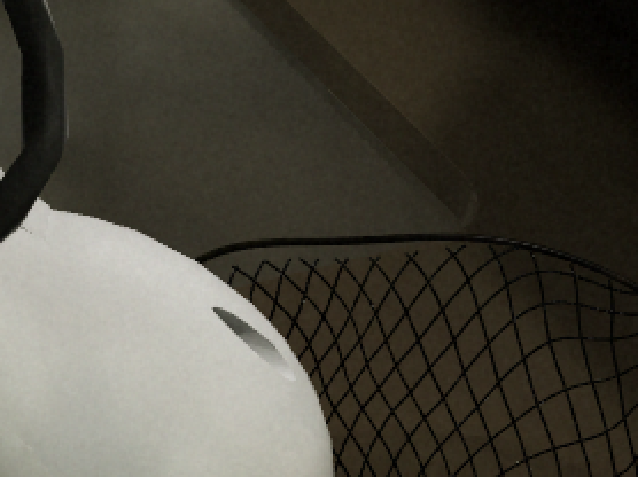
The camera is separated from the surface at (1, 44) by 1.79 m.
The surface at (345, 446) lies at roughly 1.33 m from the camera.
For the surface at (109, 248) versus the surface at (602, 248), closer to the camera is the surface at (109, 248).
